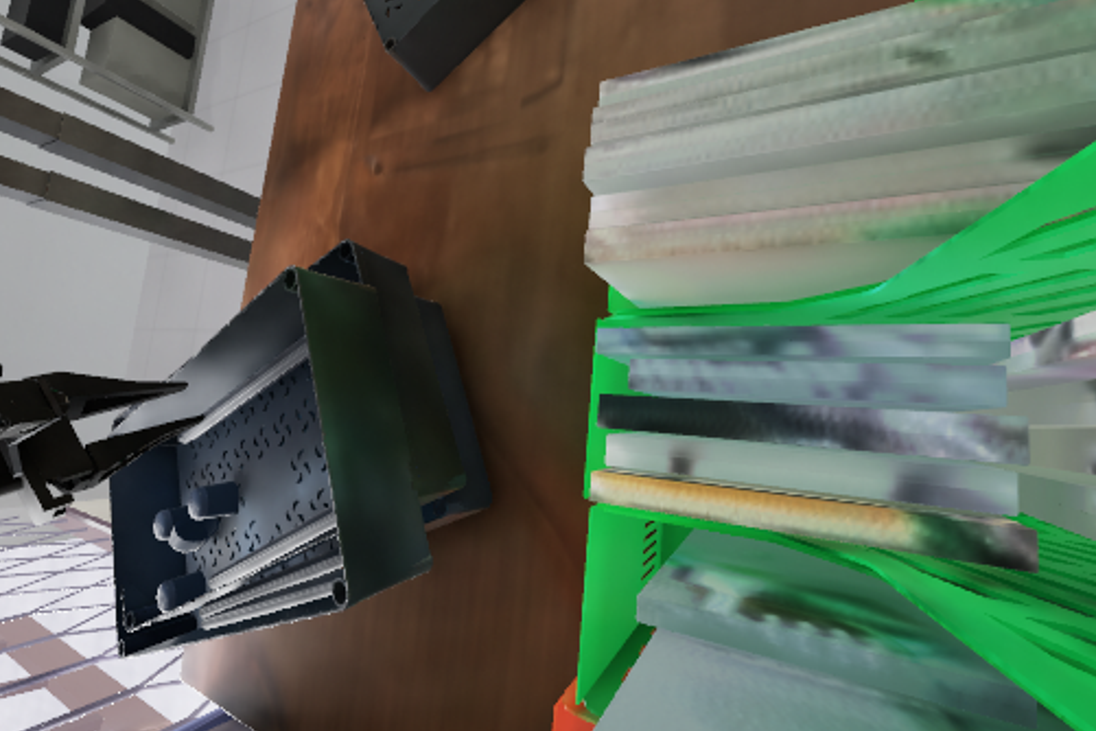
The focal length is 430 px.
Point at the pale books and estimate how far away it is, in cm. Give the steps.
Location: (994, 99)
Endpoints: (938, 81), (950, 144)
Span in the image = sqrt((950 - 938)^2 + (144 - 81)^2) = 64 px
Real span: about 1.8 cm
Depth = focal length * real span / span in the image = 430 * 1.8 / 64 = 12.1 cm
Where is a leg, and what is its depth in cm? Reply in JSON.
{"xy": [219, 414], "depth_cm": 43.1}
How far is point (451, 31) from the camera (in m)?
0.47
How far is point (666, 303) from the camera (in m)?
0.22
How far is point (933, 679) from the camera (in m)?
0.13
